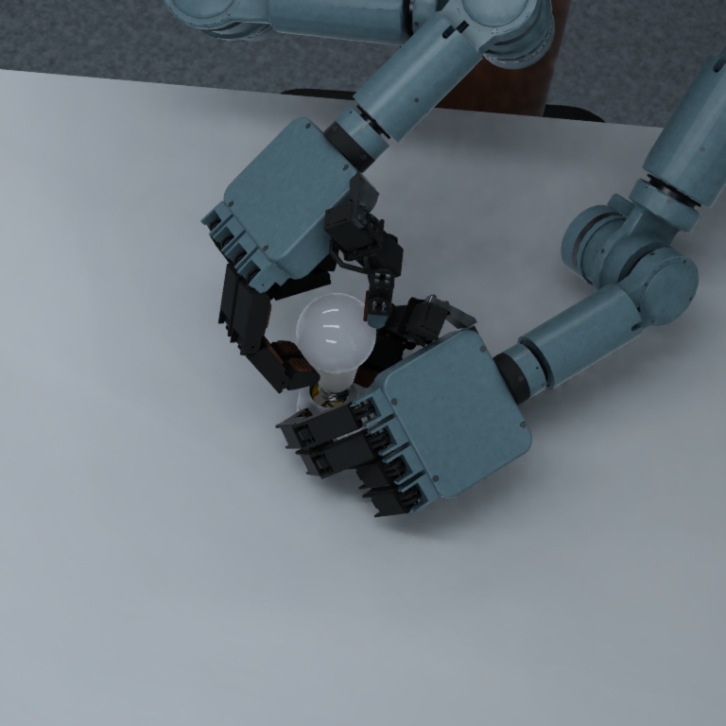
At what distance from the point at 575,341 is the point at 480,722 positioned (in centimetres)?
30.0

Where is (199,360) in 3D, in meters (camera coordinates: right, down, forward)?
(-0.136, -0.002, 1.531)

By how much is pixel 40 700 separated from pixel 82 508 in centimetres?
16.0

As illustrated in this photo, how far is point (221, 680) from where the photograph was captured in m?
1.395

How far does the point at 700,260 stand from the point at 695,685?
0.394 metres

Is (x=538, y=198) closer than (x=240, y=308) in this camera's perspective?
No

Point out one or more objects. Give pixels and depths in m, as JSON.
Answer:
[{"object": "white light bulb", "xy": [336, 345], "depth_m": 1.377}]

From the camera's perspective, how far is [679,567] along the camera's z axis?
57.80 inches

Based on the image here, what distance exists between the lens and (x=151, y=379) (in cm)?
151.9

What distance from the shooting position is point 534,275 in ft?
5.235

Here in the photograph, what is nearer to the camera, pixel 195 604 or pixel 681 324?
pixel 195 604

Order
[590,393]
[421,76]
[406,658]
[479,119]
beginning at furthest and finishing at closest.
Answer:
[479,119] > [590,393] > [406,658] > [421,76]

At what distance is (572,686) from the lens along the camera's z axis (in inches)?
55.60

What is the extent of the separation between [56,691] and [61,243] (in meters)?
0.402

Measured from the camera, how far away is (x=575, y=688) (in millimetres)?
1412

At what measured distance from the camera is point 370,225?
1.289 m

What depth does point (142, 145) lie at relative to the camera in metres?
1.635

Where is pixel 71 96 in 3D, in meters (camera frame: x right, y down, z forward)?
(-0.262, -0.240, 1.656)
